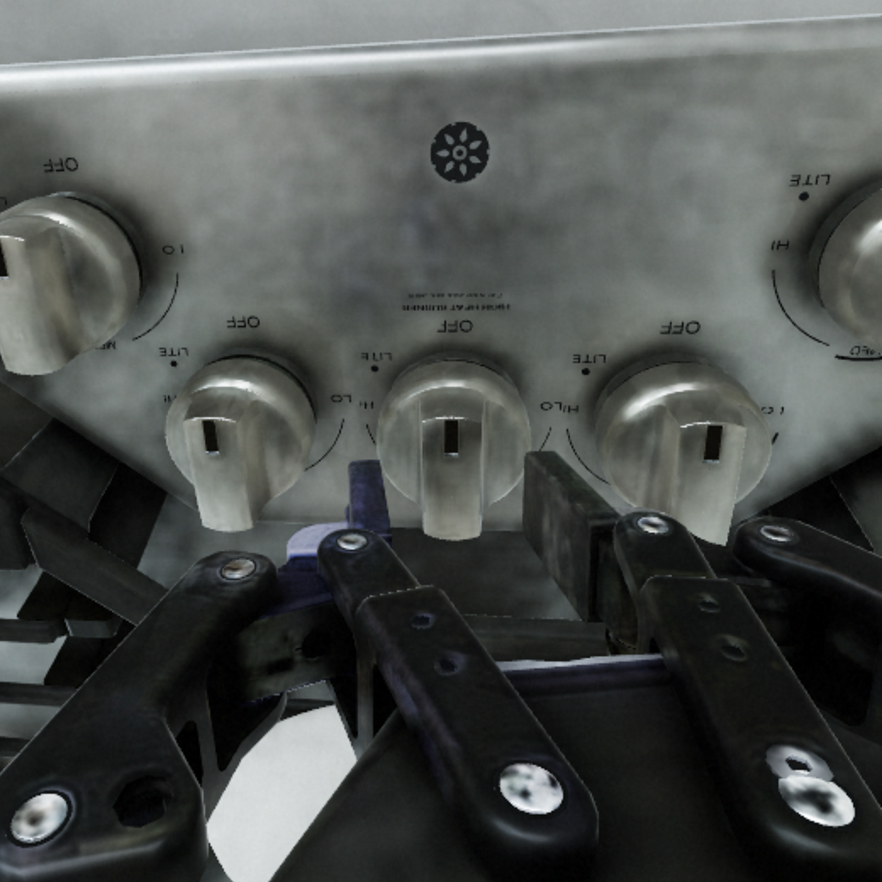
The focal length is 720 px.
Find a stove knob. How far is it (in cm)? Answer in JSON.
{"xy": [462, 418], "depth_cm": 17.8}
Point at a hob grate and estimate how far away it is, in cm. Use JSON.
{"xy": [44, 484], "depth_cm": 23.0}
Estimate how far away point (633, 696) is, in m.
0.09
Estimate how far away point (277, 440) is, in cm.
20.3
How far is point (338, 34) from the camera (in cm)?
18.5
